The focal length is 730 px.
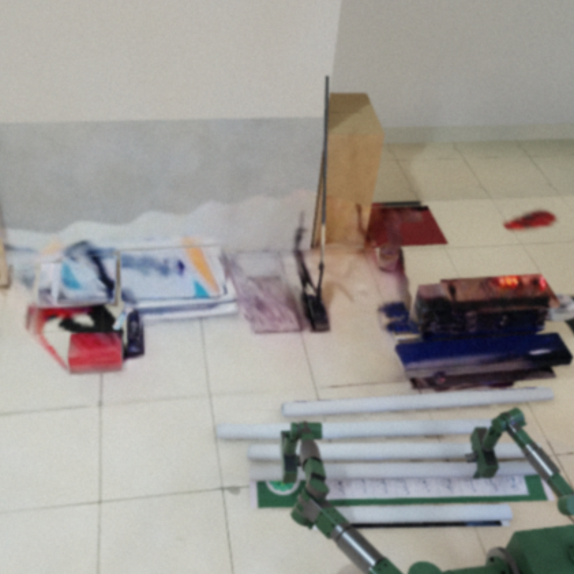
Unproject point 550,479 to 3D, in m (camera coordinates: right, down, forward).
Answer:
(0.796, 0.582, 2.228)

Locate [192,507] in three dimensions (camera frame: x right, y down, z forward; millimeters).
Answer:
(-309, 725, 2395)

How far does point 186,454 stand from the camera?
2550 millimetres

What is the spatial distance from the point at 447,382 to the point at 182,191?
1363mm

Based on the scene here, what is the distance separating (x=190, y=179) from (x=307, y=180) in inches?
20.24

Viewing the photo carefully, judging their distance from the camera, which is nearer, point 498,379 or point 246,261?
point 498,379

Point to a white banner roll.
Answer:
[528, 396]

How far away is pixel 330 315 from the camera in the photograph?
10.330 ft

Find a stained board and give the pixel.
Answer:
(285,310)

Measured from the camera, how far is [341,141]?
3.116 m

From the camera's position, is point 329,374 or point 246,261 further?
point 246,261

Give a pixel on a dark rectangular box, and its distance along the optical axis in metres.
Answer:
(449,316), 2.856 metres

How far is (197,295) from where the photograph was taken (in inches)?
119.72

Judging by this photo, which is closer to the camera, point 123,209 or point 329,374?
point 329,374

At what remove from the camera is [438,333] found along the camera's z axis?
2.892 meters

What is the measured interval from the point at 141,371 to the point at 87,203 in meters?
0.787

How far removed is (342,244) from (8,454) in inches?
69.20

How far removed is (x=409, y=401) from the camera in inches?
108.55

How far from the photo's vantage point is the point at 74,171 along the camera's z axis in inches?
117.54

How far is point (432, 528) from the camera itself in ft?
7.909
